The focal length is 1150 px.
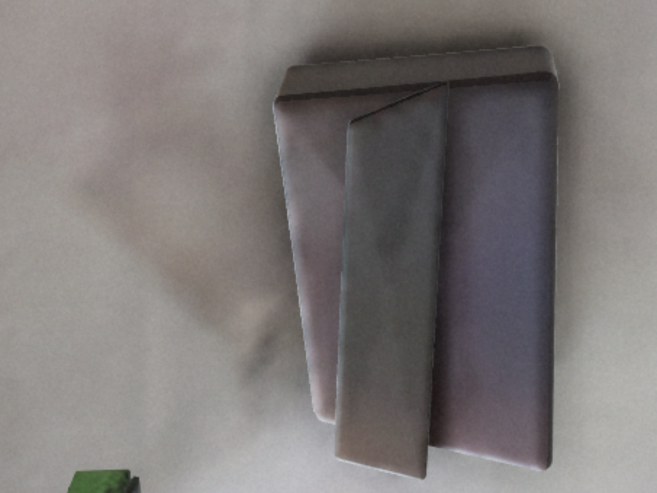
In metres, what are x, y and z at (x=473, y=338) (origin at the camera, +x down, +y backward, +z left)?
(0.016, -0.204, -0.026)

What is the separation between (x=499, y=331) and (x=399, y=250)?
24mm

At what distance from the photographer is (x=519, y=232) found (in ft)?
0.65

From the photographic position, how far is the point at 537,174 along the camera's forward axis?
0.634 ft

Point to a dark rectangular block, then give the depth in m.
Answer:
[425, 258], 0.198 m

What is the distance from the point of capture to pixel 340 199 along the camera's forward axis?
0.20 metres

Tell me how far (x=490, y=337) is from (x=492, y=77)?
0.05 meters

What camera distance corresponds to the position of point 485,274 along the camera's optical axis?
0.656 ft

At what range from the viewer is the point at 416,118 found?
190mm

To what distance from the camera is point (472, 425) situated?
0.687ft

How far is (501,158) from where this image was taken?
0.634ft

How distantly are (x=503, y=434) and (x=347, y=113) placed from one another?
0.216ft

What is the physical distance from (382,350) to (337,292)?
13mm

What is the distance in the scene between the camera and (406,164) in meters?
0.19

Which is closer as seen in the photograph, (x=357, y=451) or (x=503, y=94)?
(x=503, y=94)

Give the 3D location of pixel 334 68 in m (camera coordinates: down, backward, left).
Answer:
(-0.031, -0.205, -0.001)
